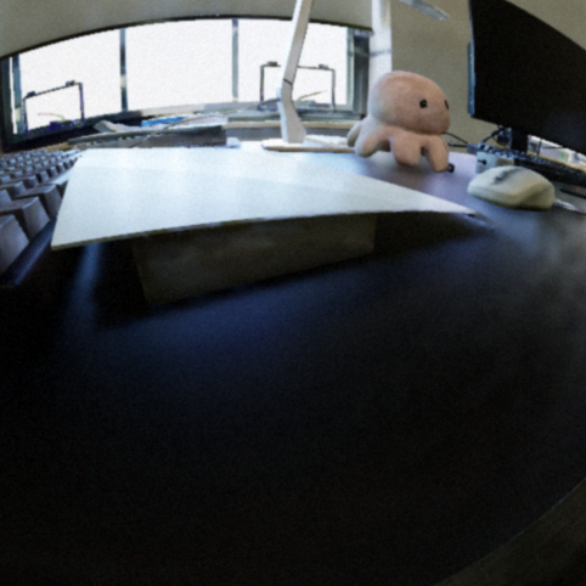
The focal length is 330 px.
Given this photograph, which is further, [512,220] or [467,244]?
[512,220]

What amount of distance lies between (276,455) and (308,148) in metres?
0.491

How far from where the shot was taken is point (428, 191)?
0.261 meters

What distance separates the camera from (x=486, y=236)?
0.164m

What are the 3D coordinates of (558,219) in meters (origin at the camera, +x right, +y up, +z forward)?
(0.239, 0.062, 0.226)

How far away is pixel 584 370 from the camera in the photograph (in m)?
0.069

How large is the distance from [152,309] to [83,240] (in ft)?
0.115

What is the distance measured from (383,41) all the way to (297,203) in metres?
1.050

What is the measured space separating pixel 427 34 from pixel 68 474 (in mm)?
1202

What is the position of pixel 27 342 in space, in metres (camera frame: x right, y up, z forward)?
(-0.066, -0.013, 0.064)

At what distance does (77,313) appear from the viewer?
88 mm

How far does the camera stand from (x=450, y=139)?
37.71 inches

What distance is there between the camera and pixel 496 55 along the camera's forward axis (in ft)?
1.537

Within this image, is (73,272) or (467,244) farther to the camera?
(467,244)

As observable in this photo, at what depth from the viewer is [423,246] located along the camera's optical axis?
14.4 cm

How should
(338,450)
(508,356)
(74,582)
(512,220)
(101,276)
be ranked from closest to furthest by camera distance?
(74,582), (338,450), (508,356), (101,276), (512,220)

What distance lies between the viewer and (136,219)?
0.074 metres
